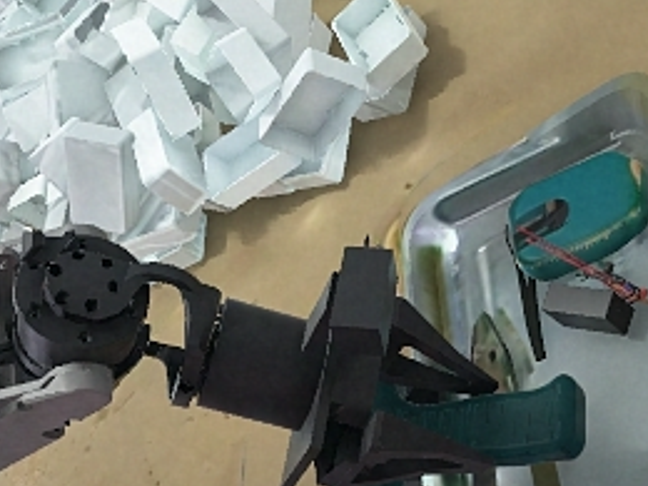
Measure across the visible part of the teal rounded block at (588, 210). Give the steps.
Physical span ≈ 9.4 cm
Edge pixels: (513, 245), (647, 184)
Span in the image = √((647 - 513)² + (245 - 184)²) = 147 px
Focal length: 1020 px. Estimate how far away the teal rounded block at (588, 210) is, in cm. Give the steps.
Distance = focal length · physical span / span in the image = 1020 · 9.4 / 147 = 65.2 cm
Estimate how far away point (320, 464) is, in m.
0.53
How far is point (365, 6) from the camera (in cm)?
85.2
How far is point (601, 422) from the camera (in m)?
0.60
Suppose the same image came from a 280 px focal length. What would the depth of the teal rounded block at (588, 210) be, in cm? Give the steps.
Distance = focal length · physical span / span in the image = 280 · 9.4 / 147 = 17.9 cm
